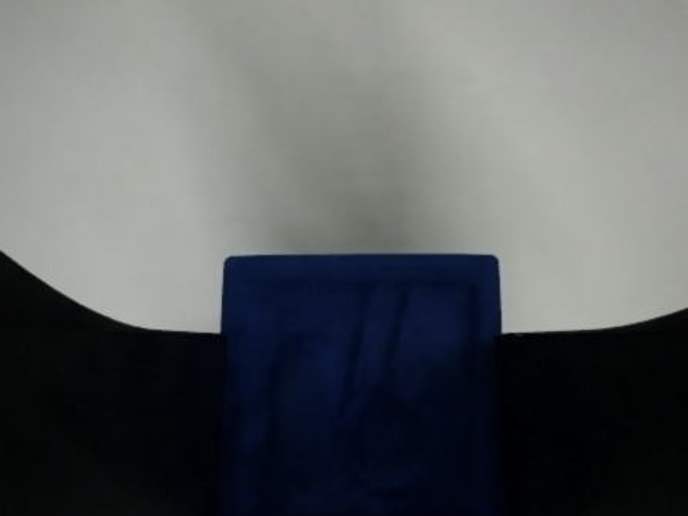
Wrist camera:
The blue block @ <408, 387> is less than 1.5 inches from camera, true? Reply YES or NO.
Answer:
NO
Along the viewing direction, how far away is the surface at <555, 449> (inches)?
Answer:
I'd estimate 2.5 inches.
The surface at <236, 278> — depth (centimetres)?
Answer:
Roughly 8.5 centimetres from the viewpoint.
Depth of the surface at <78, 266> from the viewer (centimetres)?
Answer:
I'd say 20.5 centimetres.
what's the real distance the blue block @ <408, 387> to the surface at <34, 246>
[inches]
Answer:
7.9 inches or so.
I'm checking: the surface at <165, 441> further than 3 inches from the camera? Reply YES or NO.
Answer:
NO
